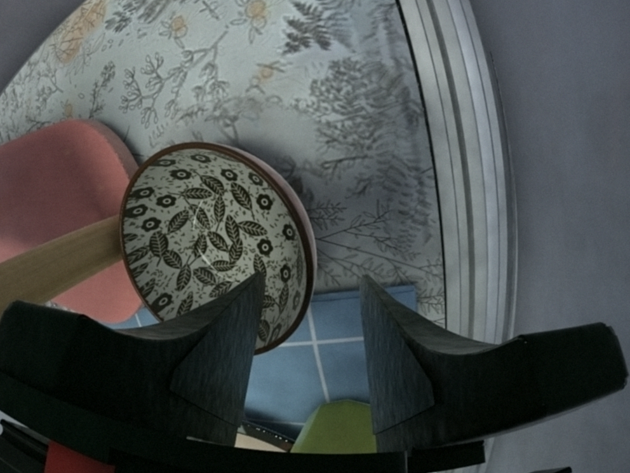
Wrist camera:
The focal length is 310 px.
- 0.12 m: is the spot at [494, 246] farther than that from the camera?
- yes
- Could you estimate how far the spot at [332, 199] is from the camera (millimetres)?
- 178 mm from the camera.
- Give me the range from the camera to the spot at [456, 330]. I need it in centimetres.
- I'd say 19.8 cm.
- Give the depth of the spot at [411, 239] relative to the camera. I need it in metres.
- Around 0.175 m.
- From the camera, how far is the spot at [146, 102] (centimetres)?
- About 18.6 cm.
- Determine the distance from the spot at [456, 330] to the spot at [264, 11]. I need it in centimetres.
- It comes to 24.0 cm.
